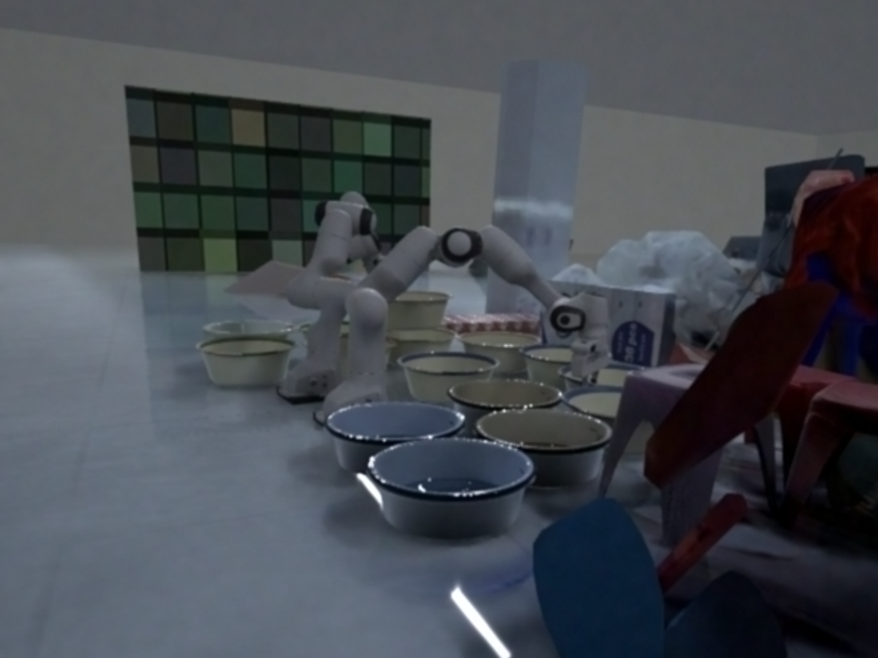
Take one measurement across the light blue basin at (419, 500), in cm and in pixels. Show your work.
Actual span ≈ 28.4 cm
Edges: (378, 488), (524, 488)
Span in pixels = 524 − 378 = 146 px
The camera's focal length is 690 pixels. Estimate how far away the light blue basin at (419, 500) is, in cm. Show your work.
Depth = focal length × actual span ÷ span in pixels = 690 × 28.4 ÷ 146 = 134.2 cm
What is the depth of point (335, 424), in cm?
176.2
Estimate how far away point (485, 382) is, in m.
2.228
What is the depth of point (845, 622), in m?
1.136
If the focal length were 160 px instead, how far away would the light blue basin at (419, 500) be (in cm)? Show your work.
Depth = focal length × actual span ÷ span in pixels = 160 × 28.4 ÷ 146 = 31.1 cm
